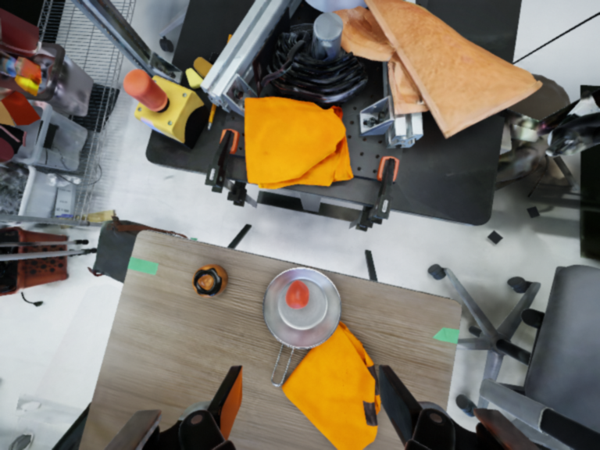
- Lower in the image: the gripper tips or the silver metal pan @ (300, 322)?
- the gripper tips
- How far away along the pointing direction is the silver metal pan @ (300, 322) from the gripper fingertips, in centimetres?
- 23.1 centimetres
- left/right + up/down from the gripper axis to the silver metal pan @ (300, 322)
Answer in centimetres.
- 0.6 centimetres left, 4.9 centimetres down
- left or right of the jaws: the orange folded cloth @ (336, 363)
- right
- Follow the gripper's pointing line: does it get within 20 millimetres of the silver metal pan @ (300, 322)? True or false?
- false
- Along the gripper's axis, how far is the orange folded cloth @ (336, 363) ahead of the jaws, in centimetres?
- 22.0 centimetres
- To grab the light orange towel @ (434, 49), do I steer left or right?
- right
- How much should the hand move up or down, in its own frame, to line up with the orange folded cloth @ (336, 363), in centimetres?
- 11.4 centimetres down
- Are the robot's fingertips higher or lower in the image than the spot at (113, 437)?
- higher
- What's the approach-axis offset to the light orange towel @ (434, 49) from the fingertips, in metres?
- 0.082 metres
